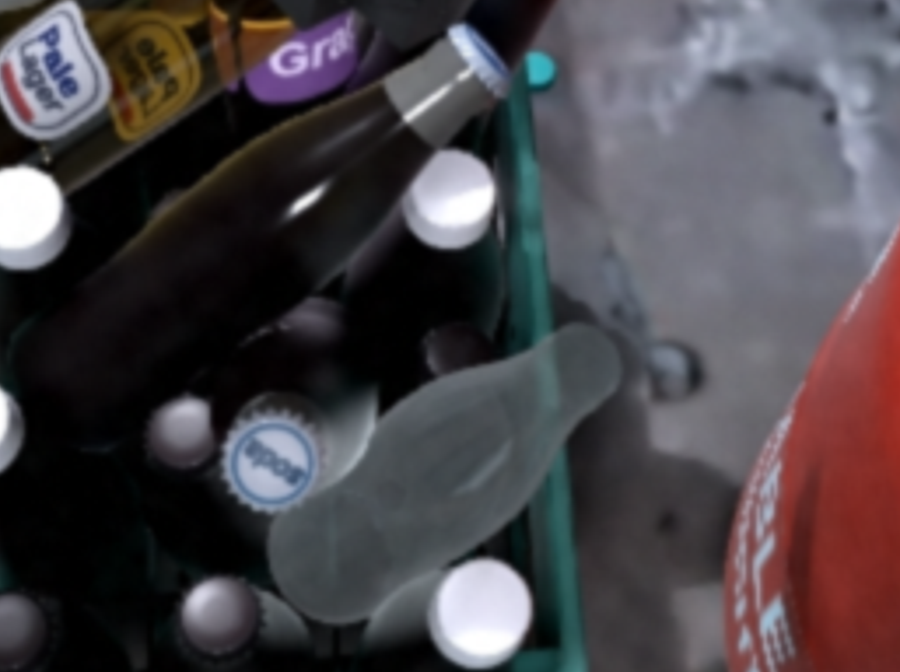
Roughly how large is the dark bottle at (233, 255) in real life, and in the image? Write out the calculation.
True span ≈ 18.8 cm
Opposite edges: (35, 414), (468, 67)
Span in the image = √((468 − 35)² + (414 − 67)²) = 555 px
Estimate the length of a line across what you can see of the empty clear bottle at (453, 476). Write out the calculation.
True span ≈ 5.3 cm
Opposite edges: (403, 401), (492, 535)
Span in the image = √((492 − 403)² + (535 − 401)²) = 161 px
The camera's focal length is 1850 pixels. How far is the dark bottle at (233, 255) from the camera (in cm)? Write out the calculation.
Distance = focal length × true span / span in the image = 1850 × 18.8 / 555 = 62.7 cm
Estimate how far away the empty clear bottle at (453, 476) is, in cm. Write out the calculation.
Distance = focal length × true span / span in the image = 1850 × 5.3 / 161 = 60.9 cm
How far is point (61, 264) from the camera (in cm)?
64.4
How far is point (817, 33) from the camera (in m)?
1.02
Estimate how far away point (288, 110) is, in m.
0.70
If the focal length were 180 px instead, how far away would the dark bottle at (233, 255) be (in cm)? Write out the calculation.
Distance = focal length × true span / span in the image = 180 × 18.8 / 555 = 6.1 cm
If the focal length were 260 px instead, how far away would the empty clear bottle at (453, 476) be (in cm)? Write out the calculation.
Distance = focal length × true span / span in the image = 260 × 5.3 / 161 = 8.6 cm
